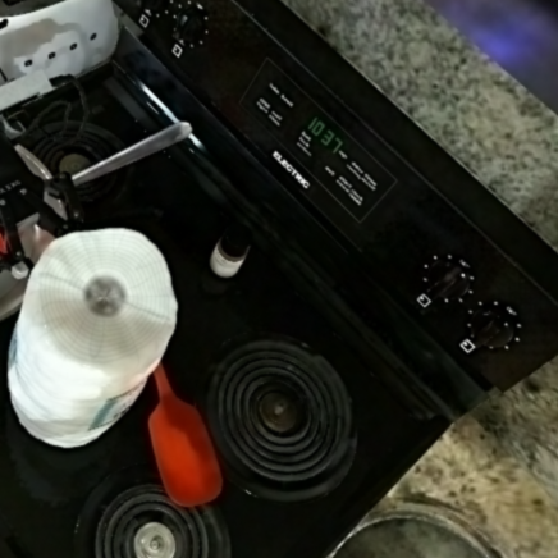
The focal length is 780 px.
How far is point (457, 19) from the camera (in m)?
0.328
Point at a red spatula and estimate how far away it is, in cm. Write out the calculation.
Location: (178, 463)
Edges: (152, 441), (203, 424)
Size in the image = sqrt((203 - 152)^2 + (441 - 424)^2) = 54 px
True size ≈ 7.0 cm
Distance = focal length * true size / size in the image = 780 * 7.0 / 54 = 101.1 cm
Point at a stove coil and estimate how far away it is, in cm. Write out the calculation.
Location: (292, 439)
Edges: (245, 355), (309, 477)
Size in the image = sqrt((309 - 245)^2 + (477 - 355)^2) = 138 px
True size ≈ 17.1 cm
Distance = focal length * true size / size in the image = 780 * 17.1 / 138 = 96.7 cm
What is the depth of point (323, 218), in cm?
102.3
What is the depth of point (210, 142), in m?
1.176
